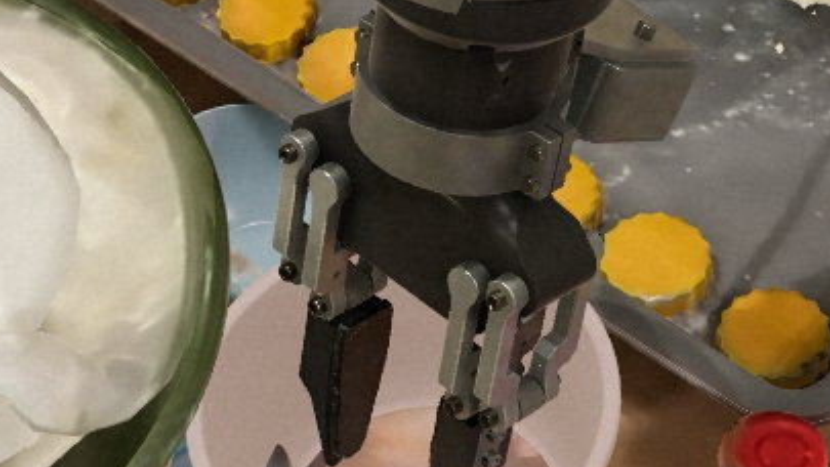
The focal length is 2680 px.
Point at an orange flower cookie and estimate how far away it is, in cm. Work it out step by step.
Pixel: (285, 3)
Edge pixels: (219, 28), (317, 1)
Span in pixels = sqrt((317 - 219)**2 + (28 - 1)**2) = 102 px
True span ~ 3.6 cm
Distance = focal length * true span / span in pixels = 2680 * 3.6 / 102 = 94.6 cm
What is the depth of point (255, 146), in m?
0.92
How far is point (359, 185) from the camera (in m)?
0.72
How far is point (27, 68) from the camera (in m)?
0.82
